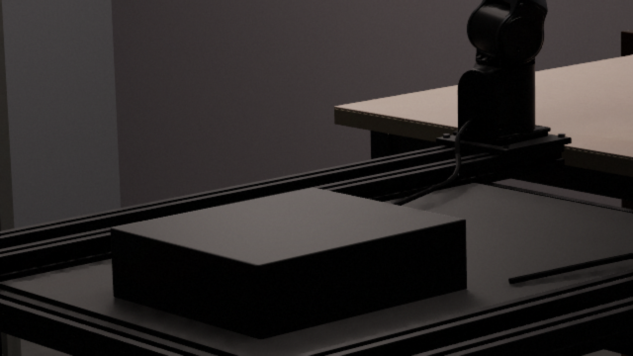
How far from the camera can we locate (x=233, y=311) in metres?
2.170

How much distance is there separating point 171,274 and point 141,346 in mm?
100

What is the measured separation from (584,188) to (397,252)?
0.794 metres

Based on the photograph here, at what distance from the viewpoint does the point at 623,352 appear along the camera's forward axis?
2199mm

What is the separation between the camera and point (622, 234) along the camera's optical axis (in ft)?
8.266

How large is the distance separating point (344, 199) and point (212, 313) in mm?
262

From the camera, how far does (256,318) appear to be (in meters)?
2.145

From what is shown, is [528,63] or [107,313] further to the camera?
[528,63]

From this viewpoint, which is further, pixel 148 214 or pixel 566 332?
pixel 148 214

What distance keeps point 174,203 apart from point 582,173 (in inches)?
23.93

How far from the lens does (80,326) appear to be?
223.6 cm

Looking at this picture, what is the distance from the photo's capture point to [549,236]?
252.0 cm

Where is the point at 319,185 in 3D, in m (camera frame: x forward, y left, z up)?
(2.763, -0.004, -0.009)

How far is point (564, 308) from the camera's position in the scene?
2.172 m

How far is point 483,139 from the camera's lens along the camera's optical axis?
2868mm

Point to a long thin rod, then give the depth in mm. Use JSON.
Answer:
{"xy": [562, 270], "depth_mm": 2343}

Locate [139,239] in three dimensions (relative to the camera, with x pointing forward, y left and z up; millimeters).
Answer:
(2267, 168, -59)

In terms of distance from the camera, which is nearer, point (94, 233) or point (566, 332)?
point (566, 332)
